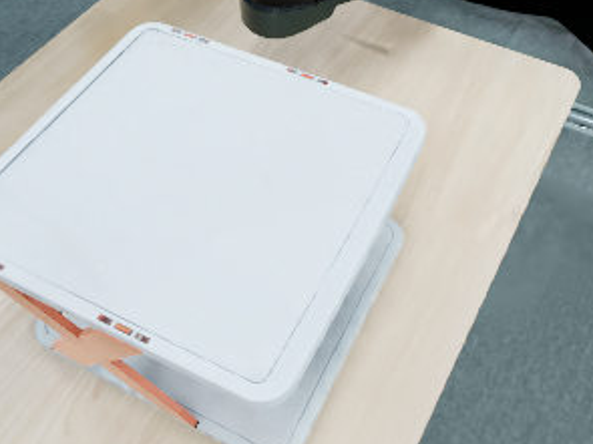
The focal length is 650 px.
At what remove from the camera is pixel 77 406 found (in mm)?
550

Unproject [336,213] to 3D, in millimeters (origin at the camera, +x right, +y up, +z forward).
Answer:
(28, 7, 427)

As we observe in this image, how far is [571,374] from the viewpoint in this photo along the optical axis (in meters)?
1.256

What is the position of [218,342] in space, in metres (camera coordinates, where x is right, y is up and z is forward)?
(-0.043, -0.067, 0.384)

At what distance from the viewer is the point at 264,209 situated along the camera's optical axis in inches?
16.99

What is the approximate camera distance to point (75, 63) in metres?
0.774

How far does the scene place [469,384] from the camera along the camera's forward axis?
1265 millimetres

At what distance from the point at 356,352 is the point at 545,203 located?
42.17 inches

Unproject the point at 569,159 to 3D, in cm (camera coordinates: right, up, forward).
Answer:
(67.4, 15.5, 153.2)

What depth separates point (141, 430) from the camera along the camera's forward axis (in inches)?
21.06

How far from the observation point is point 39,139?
47.7 centimetres

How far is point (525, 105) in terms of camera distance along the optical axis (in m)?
0.685

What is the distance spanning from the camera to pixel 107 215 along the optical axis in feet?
1.429

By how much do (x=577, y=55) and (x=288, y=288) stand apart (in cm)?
162.5

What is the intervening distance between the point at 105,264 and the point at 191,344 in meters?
0.080
